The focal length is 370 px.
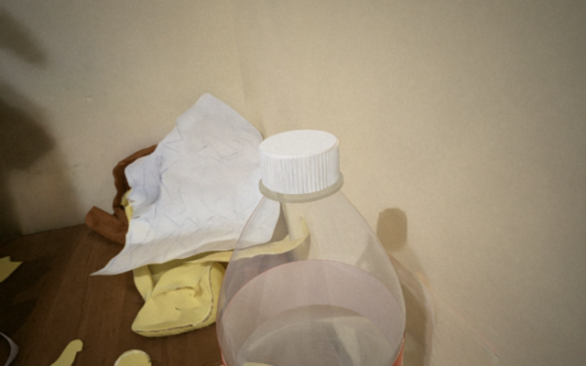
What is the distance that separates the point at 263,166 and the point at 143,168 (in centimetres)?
57.2

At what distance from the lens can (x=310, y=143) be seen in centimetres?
13.5

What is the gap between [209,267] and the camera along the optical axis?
1.674 ft

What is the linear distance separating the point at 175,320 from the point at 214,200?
0.200m

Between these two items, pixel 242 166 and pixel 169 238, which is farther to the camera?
pixel 242 166

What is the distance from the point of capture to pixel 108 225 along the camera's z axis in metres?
0.727

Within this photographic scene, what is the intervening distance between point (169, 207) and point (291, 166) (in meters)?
0.527

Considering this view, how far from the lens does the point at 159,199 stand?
2.010ft

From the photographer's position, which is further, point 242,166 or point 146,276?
point 242,166

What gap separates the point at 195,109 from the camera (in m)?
0.676

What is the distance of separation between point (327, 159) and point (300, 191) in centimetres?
1.4

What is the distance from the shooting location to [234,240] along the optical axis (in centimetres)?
57.9

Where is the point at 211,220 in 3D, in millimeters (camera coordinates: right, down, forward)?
(-134, 63, 613)

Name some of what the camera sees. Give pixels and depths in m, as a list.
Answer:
- white sheet [188,209]: 0.614 m
- long curved yellow cutout [66,360]: 0.469 m

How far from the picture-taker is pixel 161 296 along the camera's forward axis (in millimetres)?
505

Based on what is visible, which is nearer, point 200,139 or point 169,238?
point 169,238

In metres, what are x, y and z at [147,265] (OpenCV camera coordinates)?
(-0.231, 0.132, 0.591)

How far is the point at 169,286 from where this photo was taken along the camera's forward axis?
0.540 meters
